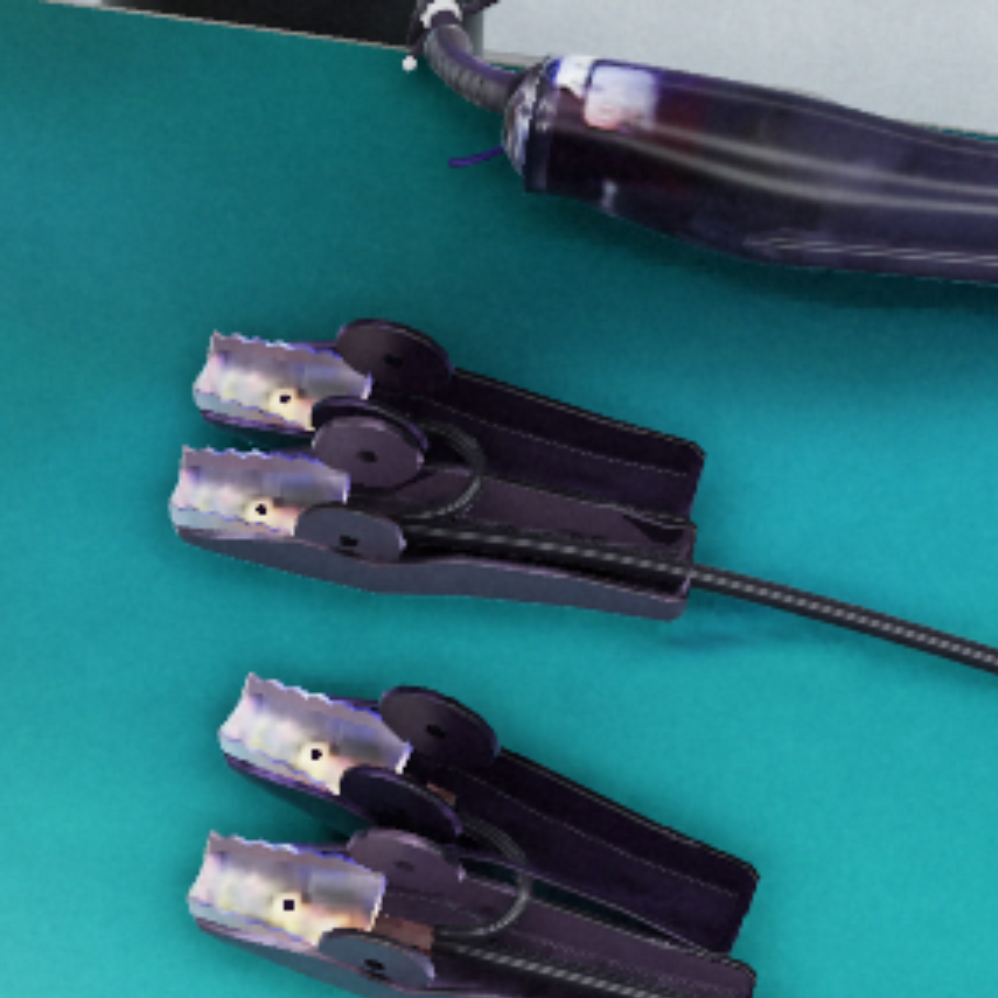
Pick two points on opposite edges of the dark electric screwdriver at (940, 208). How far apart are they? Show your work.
True size ≈ 3.4 cm
Edge pixels: (928, 279), (954, 133)
Apparent size = √((954 − 928)² + (279 − 133)²) = 148 px
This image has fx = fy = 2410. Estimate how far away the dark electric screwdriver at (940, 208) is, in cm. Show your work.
Distance from the camera = focal length × true size ÷ apparent size = 2410 × 3.4 ÷ 148 = 55.4 cm
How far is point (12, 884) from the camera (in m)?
0.518
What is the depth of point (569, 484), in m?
0.553
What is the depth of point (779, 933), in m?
0.507
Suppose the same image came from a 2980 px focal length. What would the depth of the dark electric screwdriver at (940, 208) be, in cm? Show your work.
Distance from the camera = focal length × true size ÷ apparent size = 2980 × 3.4 ÷ 148 = 68.5 cm
